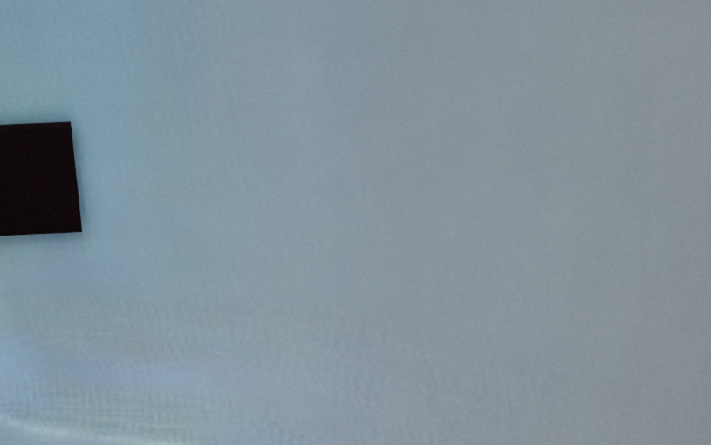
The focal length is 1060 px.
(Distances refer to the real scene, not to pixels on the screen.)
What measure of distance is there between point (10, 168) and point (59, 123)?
1.4 centimetres

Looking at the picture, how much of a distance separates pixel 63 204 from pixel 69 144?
0.013m

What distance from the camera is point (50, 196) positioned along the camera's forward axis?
0.222m

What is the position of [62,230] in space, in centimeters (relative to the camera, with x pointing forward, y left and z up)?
(22.4, 6.3, -0.2)

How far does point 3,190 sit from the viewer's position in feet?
0.724

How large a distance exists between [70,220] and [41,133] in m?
0.019

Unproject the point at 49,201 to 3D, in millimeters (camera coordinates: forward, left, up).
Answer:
(222, 65, 5)

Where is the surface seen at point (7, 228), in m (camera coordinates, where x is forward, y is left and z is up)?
(0.223, 0.074, -0.001)

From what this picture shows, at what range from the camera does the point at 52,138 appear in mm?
218

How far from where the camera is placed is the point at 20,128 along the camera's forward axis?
0.712ft

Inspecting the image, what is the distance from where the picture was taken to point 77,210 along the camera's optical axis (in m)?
0.223

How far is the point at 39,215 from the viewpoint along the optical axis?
8.77 inches

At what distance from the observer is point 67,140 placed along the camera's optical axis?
0.219 metres

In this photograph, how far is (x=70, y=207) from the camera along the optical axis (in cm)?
22.3

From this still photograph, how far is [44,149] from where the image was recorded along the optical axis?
0.219 meters
